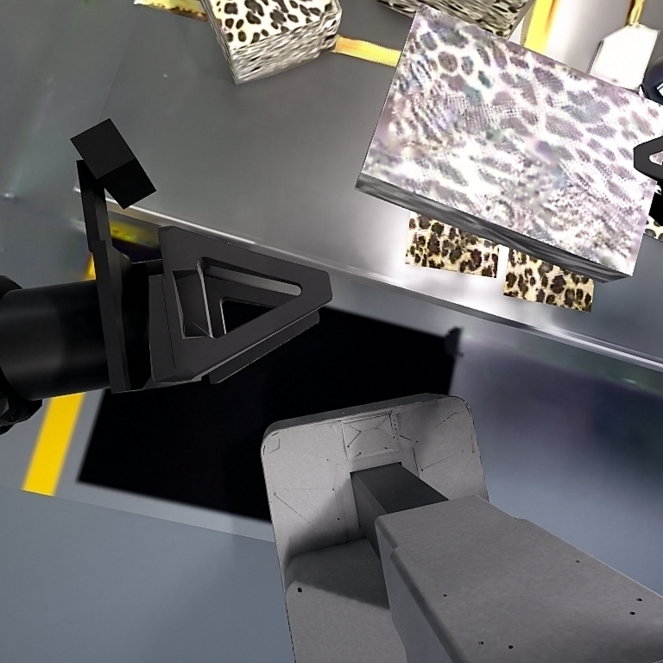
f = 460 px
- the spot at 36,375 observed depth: 21.3 cm
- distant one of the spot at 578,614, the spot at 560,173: The spot at 578,614
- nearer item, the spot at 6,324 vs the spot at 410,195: The spot at 6,324
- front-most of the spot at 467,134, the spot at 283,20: The spot at 467,134
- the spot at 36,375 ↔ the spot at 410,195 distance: 23.5 cm
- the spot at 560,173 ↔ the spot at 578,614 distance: 33.8 cm
